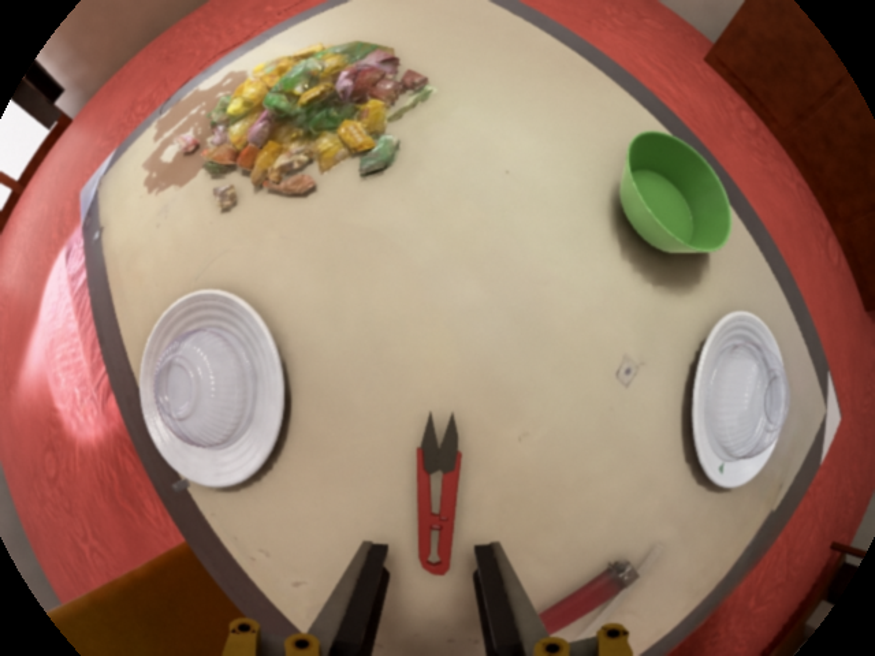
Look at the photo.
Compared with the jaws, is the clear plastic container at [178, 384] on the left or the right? The clear plastic container at [178, 384]? left.
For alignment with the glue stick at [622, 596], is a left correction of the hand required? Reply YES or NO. NO.
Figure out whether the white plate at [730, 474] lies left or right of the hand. My answer: right.
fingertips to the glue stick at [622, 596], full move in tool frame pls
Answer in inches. Move 5.2 in to the right, 3.0 in down and 1.3 in forward.
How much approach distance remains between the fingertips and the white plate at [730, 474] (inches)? Roughly 1.2 in ahead of the tips.
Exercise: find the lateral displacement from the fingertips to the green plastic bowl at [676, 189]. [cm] Should be 19.4 cm to the right.
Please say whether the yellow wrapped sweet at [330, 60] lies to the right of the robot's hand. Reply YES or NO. NO.
